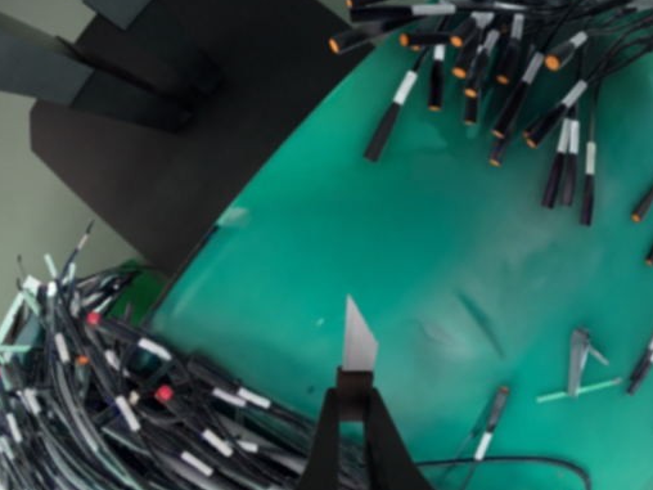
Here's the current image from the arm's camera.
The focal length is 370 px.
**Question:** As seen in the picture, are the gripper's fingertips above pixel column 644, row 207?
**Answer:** no

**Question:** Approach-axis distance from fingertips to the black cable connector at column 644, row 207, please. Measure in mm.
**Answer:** approximately 113 millimetres

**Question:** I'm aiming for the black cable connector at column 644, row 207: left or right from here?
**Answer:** right

